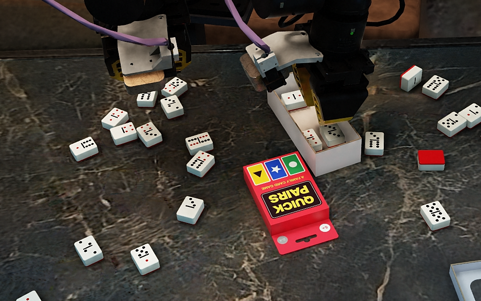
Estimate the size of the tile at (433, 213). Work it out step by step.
Physical size ≈ 3.1 cm
Edge pixels: (427, 204), (443, 228)
Size in the image = √((443 - 427)² + (228 - 204)²) = 29 px
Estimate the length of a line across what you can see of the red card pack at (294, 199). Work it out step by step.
Physical size ≈ 7.0 cm
Edge pixels: (261, 215), (318, 189)
Size in the image = √((318 - 261)² + (215 - 189)²) = 63 px
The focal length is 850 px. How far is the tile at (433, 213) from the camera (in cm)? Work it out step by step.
Depth = focal length · physical size / size in the image = 850 · 3.1 / 29 = 90.9 cm
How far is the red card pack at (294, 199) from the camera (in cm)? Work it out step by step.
Depth = focal length · physical size / size in the image = 850 · 7.0 / 63 = 94.4 cm
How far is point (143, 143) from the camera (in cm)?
104.3
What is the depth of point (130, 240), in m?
0.934
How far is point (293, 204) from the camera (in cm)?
92.8
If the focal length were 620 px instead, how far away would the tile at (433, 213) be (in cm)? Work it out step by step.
Depth = focal length · physical size / size in the image = 620 · 3.1 / 29 = 66.3 cm
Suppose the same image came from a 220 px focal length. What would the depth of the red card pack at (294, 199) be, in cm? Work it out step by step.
Depth = focal length · physical size / size in the image = 220 · 7.0 / 63 = 24.4 cm
